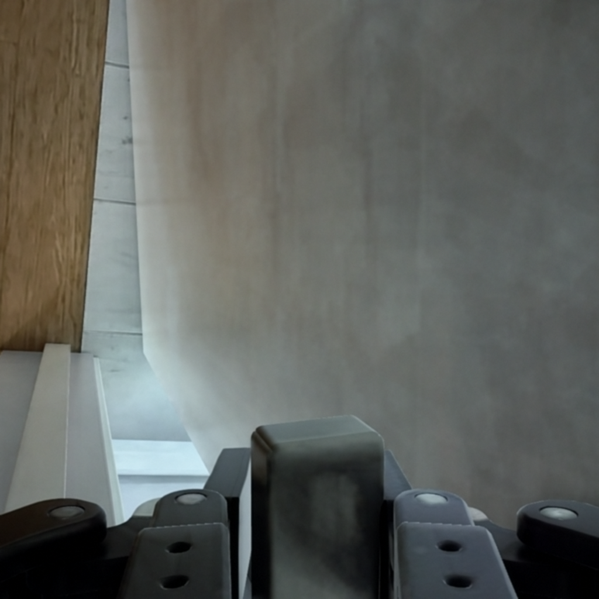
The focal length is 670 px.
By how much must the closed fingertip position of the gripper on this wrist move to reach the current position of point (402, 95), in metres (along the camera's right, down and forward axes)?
(0.028, -0.104, 0.039)

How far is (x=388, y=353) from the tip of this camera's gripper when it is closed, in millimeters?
69

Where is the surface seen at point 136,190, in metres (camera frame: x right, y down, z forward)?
(-0.241, -0.160, 0.981)

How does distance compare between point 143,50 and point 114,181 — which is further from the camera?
point 114,181

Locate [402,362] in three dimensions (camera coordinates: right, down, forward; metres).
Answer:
(0.031, 0.019, 0.202)

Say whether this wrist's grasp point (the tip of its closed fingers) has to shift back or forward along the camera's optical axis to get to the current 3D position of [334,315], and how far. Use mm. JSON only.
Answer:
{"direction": "forward", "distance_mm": 100}

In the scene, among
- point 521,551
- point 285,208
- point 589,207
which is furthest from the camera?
point 285,208

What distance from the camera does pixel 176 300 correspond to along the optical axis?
650 millimetres

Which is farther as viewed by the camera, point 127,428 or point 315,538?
point 127,428

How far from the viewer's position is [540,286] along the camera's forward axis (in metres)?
0.139

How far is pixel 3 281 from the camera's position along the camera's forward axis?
97.2cm

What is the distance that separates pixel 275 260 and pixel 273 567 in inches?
8.79

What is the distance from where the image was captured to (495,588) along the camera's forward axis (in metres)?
0.068

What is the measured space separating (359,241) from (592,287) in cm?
10.9

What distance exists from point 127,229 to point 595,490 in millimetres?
960

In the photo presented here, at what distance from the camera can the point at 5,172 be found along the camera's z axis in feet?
3.137

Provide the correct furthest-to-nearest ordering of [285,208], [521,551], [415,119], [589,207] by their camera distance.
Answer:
[285,208] > [415,119] > [589,207] > [521,551]

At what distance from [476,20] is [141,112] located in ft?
2.487

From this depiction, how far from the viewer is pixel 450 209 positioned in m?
0.171

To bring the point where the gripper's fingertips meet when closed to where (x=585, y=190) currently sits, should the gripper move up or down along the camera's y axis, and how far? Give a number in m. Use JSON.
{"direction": "up", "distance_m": 0.065}

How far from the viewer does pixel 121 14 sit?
98.2 cm

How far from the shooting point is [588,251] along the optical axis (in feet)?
0.413

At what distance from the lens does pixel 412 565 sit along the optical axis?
0.073m

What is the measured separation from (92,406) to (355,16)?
59.8 cm

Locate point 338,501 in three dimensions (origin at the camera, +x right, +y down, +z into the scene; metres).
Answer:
(0.007, 0.034, 0.112)

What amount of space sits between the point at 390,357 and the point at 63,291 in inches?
34.64

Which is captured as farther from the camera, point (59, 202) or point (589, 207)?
point (59, 202)
